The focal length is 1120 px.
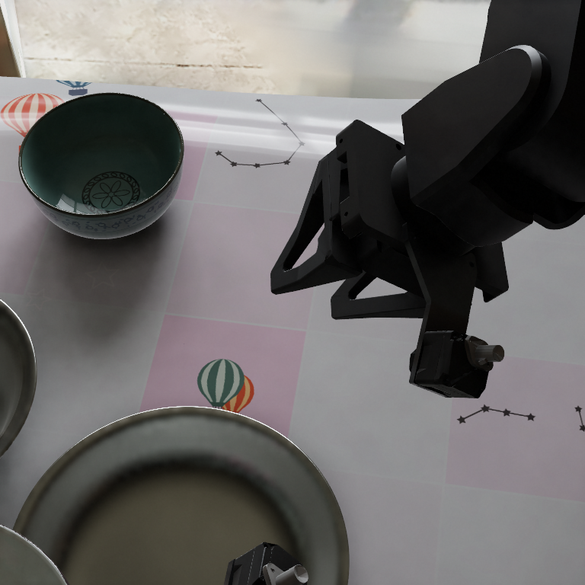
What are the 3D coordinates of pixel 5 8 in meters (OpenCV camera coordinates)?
(-0.360, -0.356, 1.405)

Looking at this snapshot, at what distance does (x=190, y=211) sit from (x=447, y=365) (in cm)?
34.1

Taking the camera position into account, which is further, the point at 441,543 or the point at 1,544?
the point at 441,543

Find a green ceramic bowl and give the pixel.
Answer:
(93, 171)

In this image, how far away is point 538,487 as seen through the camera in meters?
0.67

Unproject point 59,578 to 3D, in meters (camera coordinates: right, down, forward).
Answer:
(-0.110, 0.136, 0.531)

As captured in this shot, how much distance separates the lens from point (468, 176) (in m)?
0.49

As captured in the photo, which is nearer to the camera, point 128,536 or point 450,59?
point 128,536

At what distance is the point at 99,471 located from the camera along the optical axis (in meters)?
0.66

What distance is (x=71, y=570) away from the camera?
25.13 inches

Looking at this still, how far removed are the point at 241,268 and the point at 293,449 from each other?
16.1cm

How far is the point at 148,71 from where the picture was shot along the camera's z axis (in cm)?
153.2

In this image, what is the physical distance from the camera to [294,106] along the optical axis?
2.862ft

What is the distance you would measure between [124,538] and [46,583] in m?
0.12

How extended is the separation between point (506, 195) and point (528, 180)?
2.6cm

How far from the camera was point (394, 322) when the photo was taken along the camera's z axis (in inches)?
28.91

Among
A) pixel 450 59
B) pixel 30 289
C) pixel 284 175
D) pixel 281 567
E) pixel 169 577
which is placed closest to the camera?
pixel 281 567

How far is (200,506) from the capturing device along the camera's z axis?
0.66m
